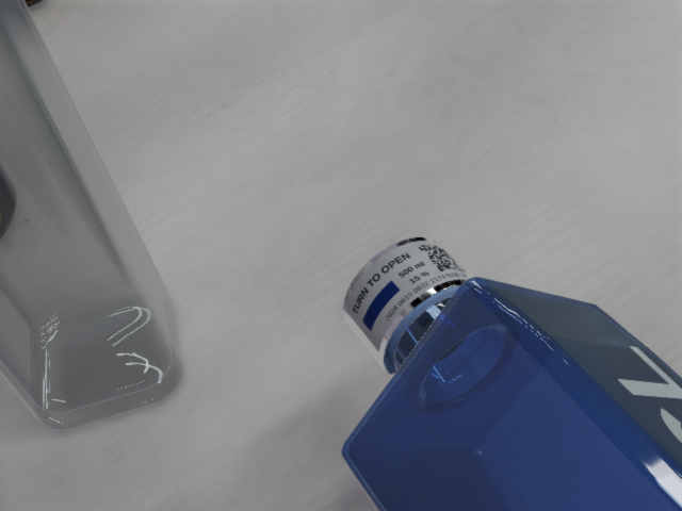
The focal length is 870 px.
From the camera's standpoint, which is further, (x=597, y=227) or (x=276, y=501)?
(x=597, y=227)

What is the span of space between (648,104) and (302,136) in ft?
0.498

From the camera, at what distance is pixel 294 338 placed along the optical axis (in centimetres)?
32.5

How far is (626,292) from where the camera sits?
31.5 centimetres

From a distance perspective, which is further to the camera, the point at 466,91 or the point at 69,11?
the point at 69,11

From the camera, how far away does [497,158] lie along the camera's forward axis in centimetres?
36.9

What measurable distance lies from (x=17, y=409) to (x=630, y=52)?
0.303 m

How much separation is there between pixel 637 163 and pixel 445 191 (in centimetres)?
7.8

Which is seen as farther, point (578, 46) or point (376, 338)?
point (578, 46)

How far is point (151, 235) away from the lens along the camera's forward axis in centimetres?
37.0

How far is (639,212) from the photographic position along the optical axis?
0.338 metres

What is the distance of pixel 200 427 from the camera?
1.003 feet

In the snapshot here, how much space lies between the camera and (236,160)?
393mm

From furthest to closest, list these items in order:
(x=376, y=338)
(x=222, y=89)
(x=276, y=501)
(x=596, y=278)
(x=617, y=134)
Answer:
(x=222, y=89) > (x=617, y=134) > (x=596, y=278) > (x=276, y=501) > (x=376, y=338)

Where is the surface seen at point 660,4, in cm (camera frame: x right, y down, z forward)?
(15.3, -12.0, 41.9)

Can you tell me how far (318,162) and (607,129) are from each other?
0.409 feet

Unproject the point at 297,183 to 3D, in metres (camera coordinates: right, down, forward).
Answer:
(-0.019, -0.031, 0.377)

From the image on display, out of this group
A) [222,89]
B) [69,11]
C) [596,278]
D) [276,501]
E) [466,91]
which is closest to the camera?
[276,501]

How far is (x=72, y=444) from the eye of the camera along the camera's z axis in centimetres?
30.9

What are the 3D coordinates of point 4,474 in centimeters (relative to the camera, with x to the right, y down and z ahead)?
(-11.8, 7.7, 30.6)

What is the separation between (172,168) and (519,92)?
0.161 meters

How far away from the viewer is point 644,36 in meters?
0.406

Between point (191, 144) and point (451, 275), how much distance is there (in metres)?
0.213
